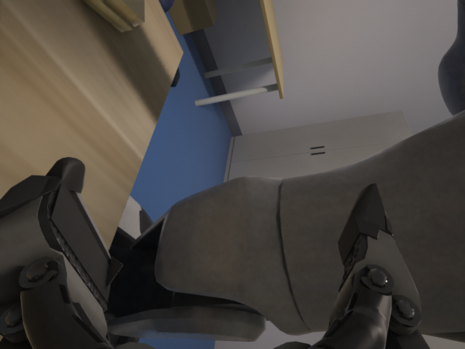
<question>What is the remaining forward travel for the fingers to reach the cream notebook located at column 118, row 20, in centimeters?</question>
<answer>30.3 centimeters</answer>
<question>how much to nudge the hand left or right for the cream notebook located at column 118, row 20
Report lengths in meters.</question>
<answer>left 0.141 meters</answer>
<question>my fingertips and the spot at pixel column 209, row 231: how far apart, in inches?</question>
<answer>9.7 inches</answer>
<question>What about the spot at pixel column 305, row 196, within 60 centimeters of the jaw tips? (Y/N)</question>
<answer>Y</answer>
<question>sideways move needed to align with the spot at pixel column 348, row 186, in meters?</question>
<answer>right 0.146 meters</answer>
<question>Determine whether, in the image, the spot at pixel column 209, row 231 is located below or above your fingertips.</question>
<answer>below</answer>
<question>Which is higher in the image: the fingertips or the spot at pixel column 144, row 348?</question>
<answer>the fingertips</answer>
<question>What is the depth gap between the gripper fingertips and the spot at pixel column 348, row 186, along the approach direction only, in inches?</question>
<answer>5.6 inches</answer>
